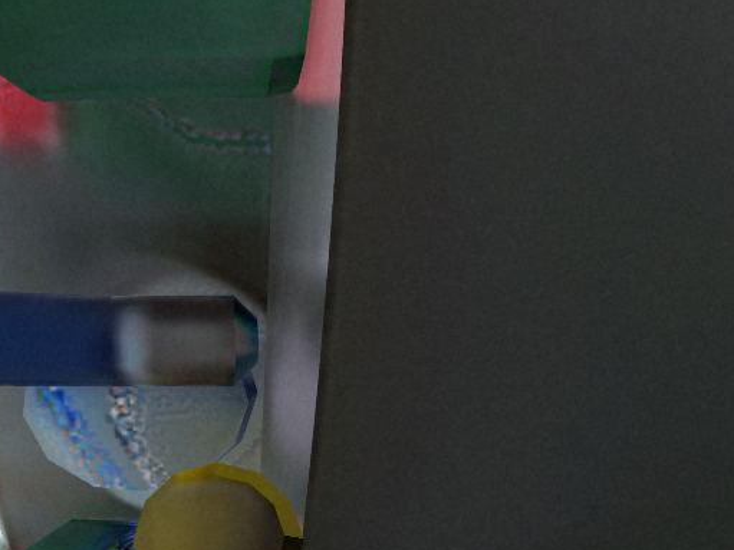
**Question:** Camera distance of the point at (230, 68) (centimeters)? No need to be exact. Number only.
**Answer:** 14

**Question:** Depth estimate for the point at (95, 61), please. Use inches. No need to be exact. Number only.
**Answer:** 5

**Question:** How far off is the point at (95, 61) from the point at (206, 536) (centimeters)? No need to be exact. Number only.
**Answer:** 11

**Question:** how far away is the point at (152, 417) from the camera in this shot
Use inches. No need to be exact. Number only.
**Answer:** 9

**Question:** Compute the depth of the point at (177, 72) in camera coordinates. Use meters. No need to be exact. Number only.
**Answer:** 0.14

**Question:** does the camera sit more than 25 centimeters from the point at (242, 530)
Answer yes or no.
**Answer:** no

